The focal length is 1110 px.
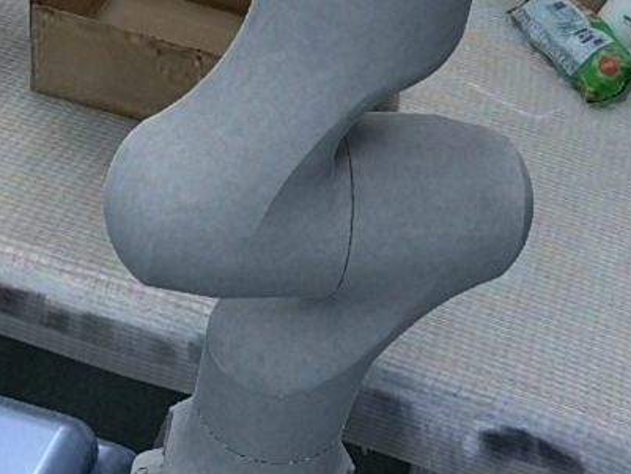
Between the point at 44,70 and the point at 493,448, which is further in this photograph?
the point at 44,70

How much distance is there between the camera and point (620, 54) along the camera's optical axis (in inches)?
55.37

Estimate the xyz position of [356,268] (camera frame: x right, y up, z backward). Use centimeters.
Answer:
(2.3, -1.8, -62.2)

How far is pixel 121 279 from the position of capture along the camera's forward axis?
1.045 meters

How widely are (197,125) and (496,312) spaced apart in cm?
58.6

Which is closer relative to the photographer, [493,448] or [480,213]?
[480,213]

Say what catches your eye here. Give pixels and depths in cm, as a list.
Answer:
- snack bag (549, 24): 143.3 cm

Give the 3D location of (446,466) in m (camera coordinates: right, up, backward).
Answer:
(0.128, -0.224, -1.084)

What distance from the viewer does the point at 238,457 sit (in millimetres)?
756

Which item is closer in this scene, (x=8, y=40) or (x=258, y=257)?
(x=258, y=257)

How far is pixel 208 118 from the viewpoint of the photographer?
0.585 meters

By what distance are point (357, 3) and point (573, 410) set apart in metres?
0.615

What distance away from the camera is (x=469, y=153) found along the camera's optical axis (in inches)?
24.98

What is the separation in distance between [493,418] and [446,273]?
424 millimetres

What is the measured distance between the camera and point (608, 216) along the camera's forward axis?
4.075 feet

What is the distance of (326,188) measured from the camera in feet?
1.957

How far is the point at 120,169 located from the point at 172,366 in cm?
50.5

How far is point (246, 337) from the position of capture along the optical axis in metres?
0.708
